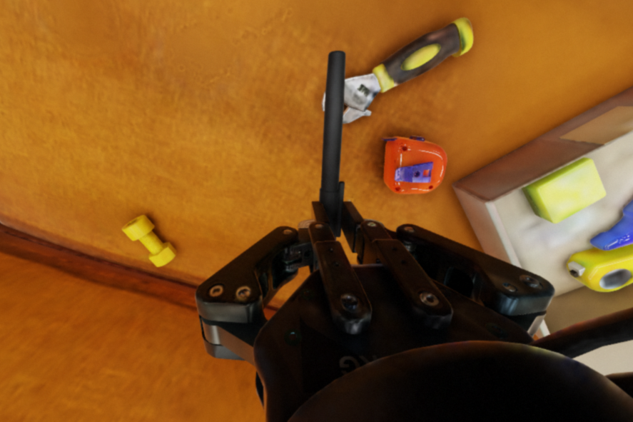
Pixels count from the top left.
- Does the adjustable wrench located at <402, 72> sit on the left-hand side of the gripper in this picture? Answer yes or no.
- no
- From the fingertips, how would one move along the gripper's axes to arrive at the orange-red tape measure located at <401, 171> (inches)? Round it.
- It's 3 inches right, 1 inch up and 2 inches forward.
- To line the hand up with the yellow tape measure located at <592, 262>, how far left or right, and how far up or down (inches)? Round it.
- That's 13 inches right and 4 inches down.
- From the tips of the fingers, how far forward along the approach axis is the yellow tape measure located at <592, 262> (inches)? Round it.
- 2 inches from the fingertips.
